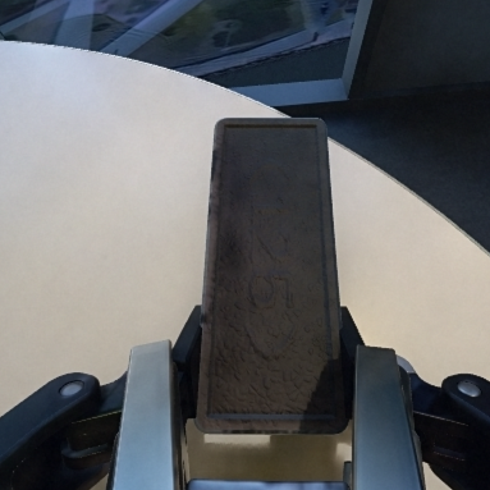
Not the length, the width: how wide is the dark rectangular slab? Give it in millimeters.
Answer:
Approximately 48 mm.
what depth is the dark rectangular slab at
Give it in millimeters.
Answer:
104 mm.
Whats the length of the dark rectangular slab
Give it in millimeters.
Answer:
Roughly 124 mm.
